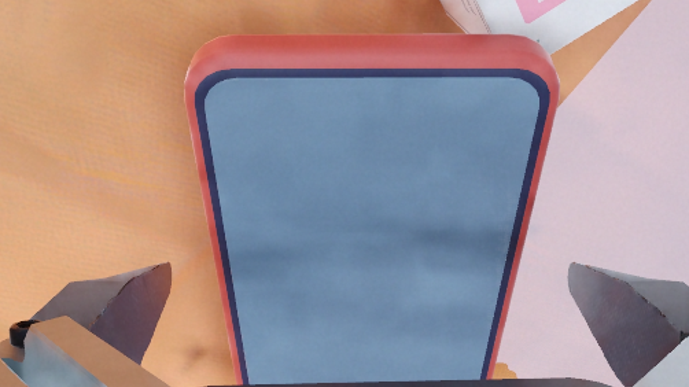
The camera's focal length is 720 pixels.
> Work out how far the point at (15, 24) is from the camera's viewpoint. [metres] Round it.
0.16 metres
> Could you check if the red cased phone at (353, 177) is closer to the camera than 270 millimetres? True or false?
true
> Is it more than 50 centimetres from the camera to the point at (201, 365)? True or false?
false
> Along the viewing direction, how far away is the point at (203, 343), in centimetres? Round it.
23 centimetres
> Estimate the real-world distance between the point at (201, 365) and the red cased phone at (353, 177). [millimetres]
106 millimetres
